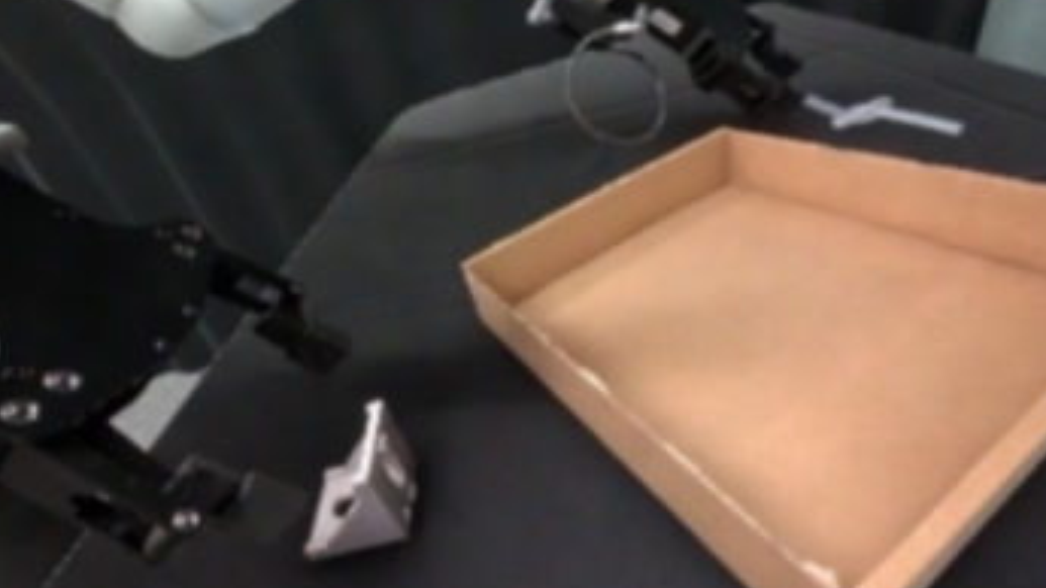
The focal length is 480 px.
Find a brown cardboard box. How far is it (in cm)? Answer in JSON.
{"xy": [804, 292], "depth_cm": 23.3}
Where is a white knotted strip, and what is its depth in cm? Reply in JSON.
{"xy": [859, 116], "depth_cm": 34.2}
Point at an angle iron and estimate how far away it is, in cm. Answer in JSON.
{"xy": [386, 486], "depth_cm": 17.5}
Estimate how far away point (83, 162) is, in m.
1.220
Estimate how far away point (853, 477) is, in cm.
16.1
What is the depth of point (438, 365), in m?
0.260
